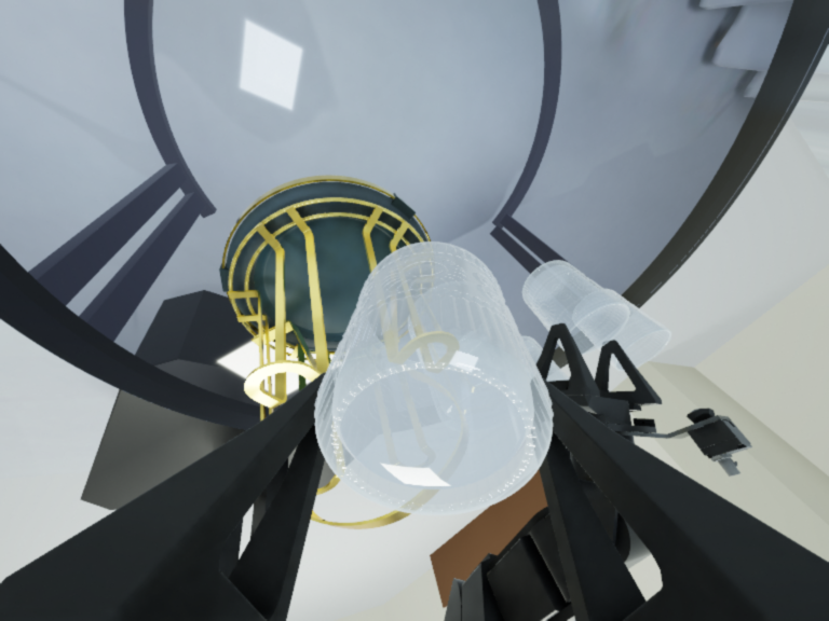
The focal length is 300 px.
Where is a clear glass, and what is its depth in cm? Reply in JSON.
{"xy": [473, 392], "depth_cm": 8.0}
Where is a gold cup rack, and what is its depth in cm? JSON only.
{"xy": [318, 368], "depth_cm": 16.0}
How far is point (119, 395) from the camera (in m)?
0.55
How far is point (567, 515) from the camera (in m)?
0.08
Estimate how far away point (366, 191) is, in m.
0.25
